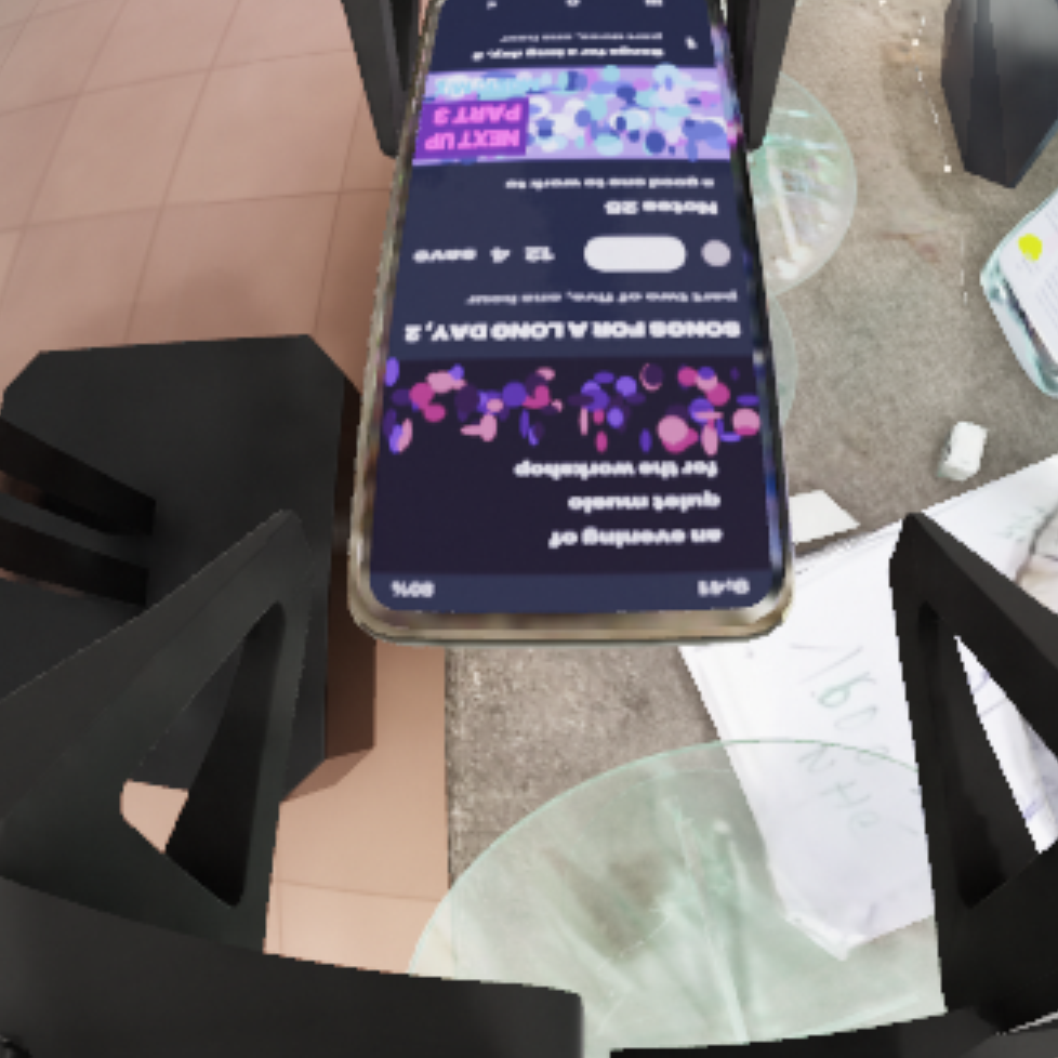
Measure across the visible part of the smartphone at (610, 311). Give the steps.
True size: about 7.2 cm
Edge pixels: (374, 311), (769, 311)
Size in the image = 769 - 374 = 395 px
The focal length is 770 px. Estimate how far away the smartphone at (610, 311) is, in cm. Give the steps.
Distance from the camera = focal length * true size / size in the image = 770 * 7.2 / 395 = 14.0 cm
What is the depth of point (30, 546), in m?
0.641
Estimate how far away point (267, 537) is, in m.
0.108
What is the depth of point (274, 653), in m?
0.109
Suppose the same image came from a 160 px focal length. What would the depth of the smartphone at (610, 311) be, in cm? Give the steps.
Distance from the camera = focal length * true size / size in the image = 160 * 7.2 / 395 = 2.9 cm
